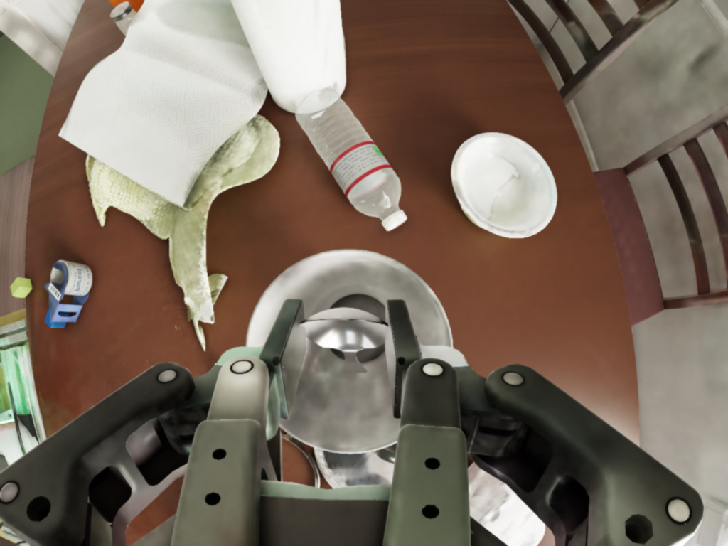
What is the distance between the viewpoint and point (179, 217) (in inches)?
15.55

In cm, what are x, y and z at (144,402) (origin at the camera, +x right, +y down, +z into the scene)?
(-4.8, 2.8, 6.3)

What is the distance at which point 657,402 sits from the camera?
0.841 meters

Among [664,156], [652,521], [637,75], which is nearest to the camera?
[652,521]

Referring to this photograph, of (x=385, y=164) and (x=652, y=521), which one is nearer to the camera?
(x=652, y=521)

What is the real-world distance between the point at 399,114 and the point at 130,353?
0.509 metres

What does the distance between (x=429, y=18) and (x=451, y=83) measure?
15.2 cm

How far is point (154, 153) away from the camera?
385 millimetres

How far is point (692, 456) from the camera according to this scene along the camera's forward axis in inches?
24.88

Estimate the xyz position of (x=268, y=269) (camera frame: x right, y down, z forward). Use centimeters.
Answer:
(-11.9, -0.4, 42.5)

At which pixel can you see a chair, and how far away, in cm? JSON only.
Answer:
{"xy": [591, 69], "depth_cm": 54.7}

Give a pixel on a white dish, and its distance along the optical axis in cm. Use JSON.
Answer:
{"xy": [520, 177], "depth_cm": 40.9}

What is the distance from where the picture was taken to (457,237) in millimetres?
428

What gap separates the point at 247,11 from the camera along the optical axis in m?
0.255

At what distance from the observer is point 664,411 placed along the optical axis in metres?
0.800

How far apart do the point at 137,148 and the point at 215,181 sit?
0.424ft

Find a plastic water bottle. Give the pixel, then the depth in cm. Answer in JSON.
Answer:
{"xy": [370, 164], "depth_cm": 37.5}

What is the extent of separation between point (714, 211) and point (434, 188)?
2.379 feet

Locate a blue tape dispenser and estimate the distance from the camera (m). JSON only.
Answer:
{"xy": [74, 284], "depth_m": 0.384}

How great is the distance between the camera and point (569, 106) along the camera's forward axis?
1.121m

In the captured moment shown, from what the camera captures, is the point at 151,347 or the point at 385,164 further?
the point at 151,347
